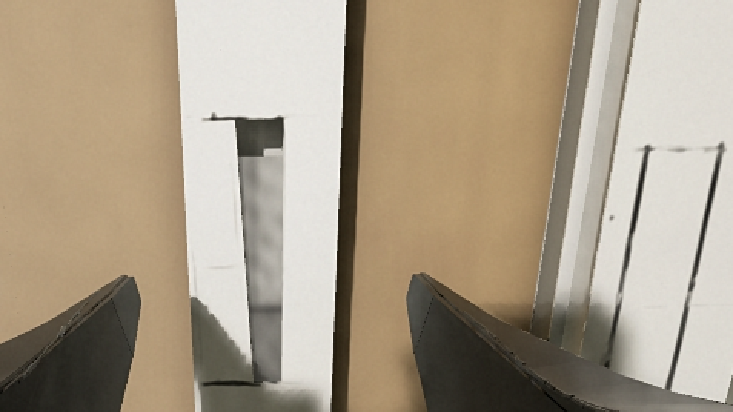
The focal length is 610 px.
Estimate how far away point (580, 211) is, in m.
0.168
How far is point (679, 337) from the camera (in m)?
0.160
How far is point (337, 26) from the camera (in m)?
0.153
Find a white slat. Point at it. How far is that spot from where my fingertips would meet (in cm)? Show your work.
Where the fingertips would meet: at (271, 268), depth ≈ 14.4 cm
White slat: at (255, 11), depth ≈ 15.2 cm
Forward = object depth - fingertip depth = 15.2 - 14.4 = 0.8 cm
Right of the fingertips ≈ -0.4 cm
Down from the fingertips ≈ -6.2 cm
Straight-line distance = √(forward² + right² + down²) = √(0.8² + (-0.4)² + (-6.2)²) = 6.3 cm
